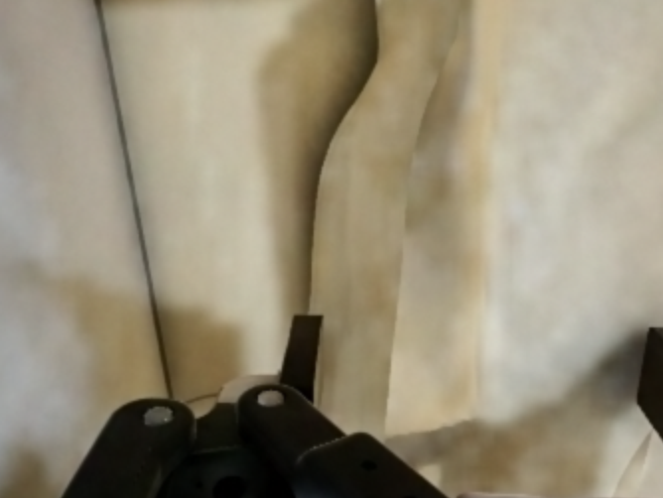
### Between the surface at (84, 433) and the surface at (445, 165), what's the distance? (in centimeters)
9.6

### Which is closer to the camera if you compare the surface at (513, 175) and the surface at (570, 370)?
surface at (513, 175)

### Identify the one closer to the camera: the surface at (340, 322) or the surface at (445, 165).
surface at (445, 165)

### Which is at a greater distance from the camera, the surface at (122, 342) or the surface at (84, 433)?
surface at (122, 342)

### distance from camera to the surface at (145, 385)? (in centimeters)
18.7

### I want to know how far the surface at (340, 322) is from the surface at (513, 175). (in centimeters)
9.2

